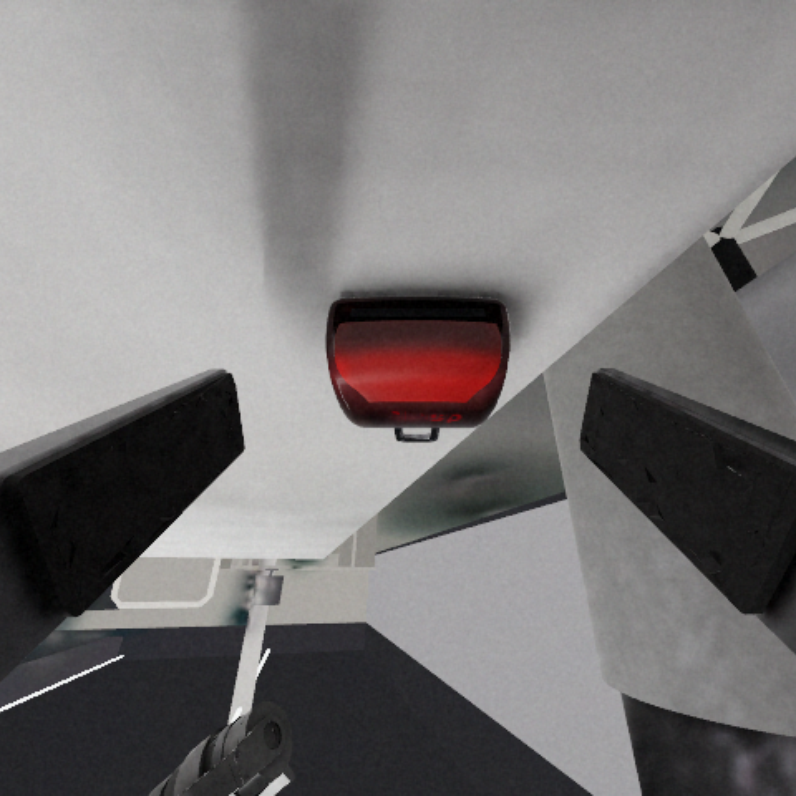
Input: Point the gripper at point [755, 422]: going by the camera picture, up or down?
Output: down
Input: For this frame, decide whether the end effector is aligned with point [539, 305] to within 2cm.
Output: no
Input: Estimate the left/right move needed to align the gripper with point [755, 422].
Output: right 20.0cm
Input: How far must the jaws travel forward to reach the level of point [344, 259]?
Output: 0.9cm
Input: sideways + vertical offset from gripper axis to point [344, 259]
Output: left 1.8cm, up 3.8cm
